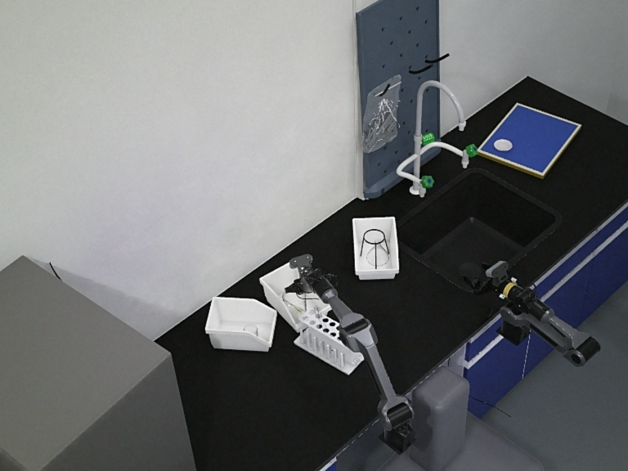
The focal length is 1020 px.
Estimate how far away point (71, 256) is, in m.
3.08
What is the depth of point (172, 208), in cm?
330.4
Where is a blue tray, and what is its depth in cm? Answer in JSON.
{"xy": [542, 129], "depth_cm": 429.2}
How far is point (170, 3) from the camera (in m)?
2.86
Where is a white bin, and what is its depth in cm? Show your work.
Position in the image: (227, 322)
Opposite edges: (207, 322), (274, 326)
Apparent span = sqrt((274 - 207)**2 + (326 - 322)**2) = 67 px
Actual span ~ 23.4 cm
Depth = focal length * actual span / apparent span = 1020 * 23.4 / 67 = 356.2 cm
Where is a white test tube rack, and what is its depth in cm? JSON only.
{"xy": [342, 360], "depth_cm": 342.3}
